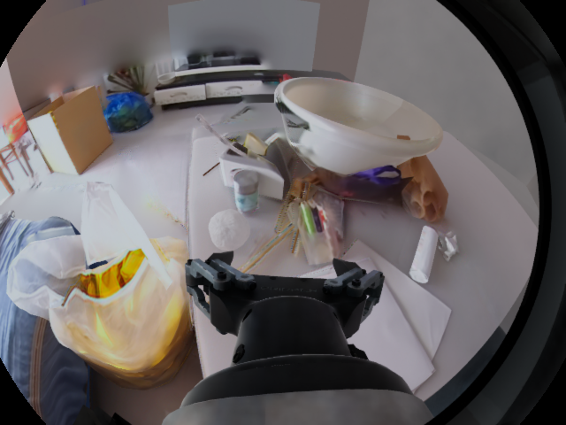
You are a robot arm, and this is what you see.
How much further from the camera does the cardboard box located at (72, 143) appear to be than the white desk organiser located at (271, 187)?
About 58 cm.

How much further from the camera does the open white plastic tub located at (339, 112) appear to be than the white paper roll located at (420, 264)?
About 33 cm.

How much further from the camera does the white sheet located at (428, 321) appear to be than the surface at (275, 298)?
About 20 cm.

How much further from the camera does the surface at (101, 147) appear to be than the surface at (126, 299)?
About 99 cm.

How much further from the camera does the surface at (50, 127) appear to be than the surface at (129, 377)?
About 44 cm.

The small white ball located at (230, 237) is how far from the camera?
About 32 cm.

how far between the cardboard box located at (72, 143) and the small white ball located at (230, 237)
About 167 cm.

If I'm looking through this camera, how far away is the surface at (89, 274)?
About 34 cm.

